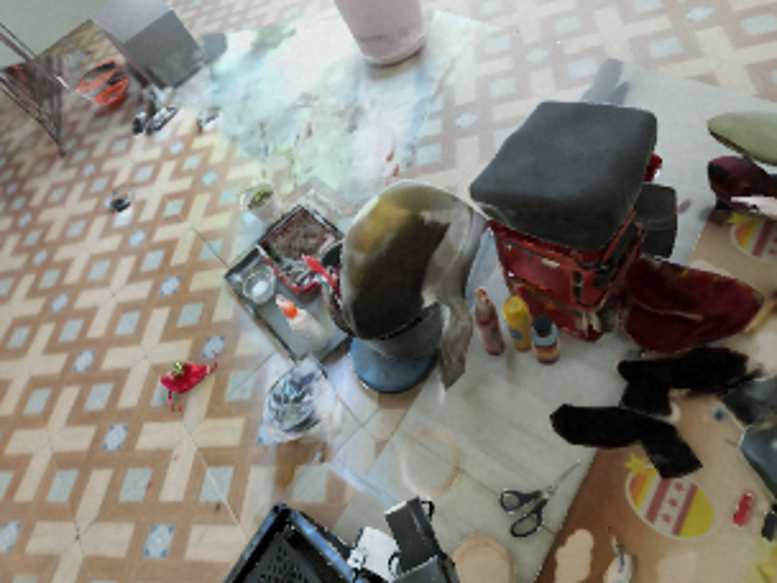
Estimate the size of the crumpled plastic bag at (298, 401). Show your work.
Real size ≈ 21.9 cm
Edges: (268, 432), (327, 373)
Apparent size = √((327 - 268)² + (432 - 373)²) = 83 px
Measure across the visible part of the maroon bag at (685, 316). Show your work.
Real size ≈ 19.8 cm
Edges: (676, 352), (698, 269)
Apparent size = √((698 - 676)² + (352 - 269)²) = 86 px
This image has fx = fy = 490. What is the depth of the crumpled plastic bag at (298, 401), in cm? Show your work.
Depth = focal length · real size / apparent size = 490 · 21.9 / 83 = 129.3 cm
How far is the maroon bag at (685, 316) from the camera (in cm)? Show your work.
Depth = focal length · real size / apparent size = 490 · 19.8 / 86 = 112.8 cm
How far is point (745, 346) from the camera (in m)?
1.123
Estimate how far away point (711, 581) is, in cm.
92.3
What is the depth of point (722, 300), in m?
1.104
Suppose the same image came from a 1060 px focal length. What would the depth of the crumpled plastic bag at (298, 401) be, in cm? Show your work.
Depth = focal length · real size / apparent size = 1060 · 21.9 / 83 = 279.7 cm
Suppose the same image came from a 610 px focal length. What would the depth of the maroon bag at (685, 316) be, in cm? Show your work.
Depth = focal length · real size / apparent size = 610 · 19.8 / 86 = 140.4 cm
